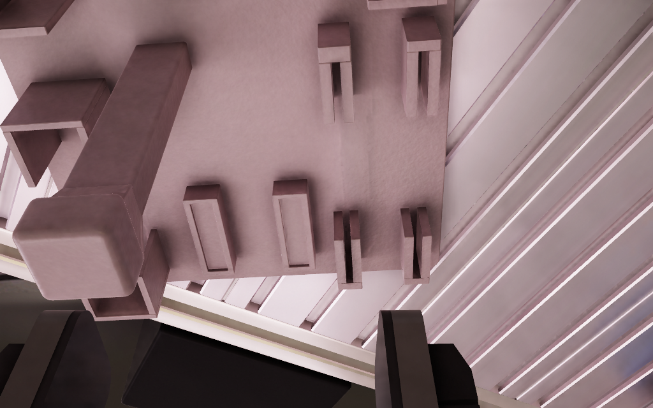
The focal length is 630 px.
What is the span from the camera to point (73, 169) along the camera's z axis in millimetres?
213

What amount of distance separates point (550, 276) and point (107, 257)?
0.972 feet

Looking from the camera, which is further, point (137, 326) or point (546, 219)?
point (137, 326)

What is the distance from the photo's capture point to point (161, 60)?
0.273 meters

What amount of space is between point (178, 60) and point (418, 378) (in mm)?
216

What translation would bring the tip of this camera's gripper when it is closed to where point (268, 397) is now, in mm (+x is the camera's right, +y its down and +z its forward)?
(-101, 363, 1155)

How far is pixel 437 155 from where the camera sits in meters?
0.328

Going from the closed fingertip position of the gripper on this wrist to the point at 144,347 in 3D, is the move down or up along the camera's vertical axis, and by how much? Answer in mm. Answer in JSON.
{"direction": "down", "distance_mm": 257}

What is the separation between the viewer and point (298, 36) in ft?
0.936

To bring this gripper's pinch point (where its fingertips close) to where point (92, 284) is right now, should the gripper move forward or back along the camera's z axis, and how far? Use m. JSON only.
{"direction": "forward", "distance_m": 0.082}

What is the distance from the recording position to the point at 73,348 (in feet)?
0.326

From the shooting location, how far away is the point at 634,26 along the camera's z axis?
0.297m

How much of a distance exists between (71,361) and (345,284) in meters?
0.263

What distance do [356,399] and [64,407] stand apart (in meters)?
1.783

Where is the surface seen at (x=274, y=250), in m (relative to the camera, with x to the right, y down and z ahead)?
(-0.031, 0.028, 0.372)

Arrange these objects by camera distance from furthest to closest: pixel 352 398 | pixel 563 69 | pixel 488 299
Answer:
pixel 352 398 > pixel 488 299 > pixel 563 69

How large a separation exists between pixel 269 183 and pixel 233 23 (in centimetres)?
9.2

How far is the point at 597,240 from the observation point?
1.263 feet

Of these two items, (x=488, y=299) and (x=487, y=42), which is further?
(x=488, y=299)

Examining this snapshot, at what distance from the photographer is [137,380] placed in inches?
48.19

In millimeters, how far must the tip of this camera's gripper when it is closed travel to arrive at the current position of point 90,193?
112

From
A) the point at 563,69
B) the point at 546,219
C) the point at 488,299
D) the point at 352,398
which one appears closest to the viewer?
the point at 563,69

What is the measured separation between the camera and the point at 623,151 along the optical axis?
1.102ft

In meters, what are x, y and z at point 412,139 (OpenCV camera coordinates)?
(0.044, -0.033, 0.322)

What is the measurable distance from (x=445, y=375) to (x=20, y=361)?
0.213 ft

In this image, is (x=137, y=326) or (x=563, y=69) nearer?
(x=563, y=69)

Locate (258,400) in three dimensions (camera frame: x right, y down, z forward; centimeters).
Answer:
(-13.8, 39.7, 126.9)
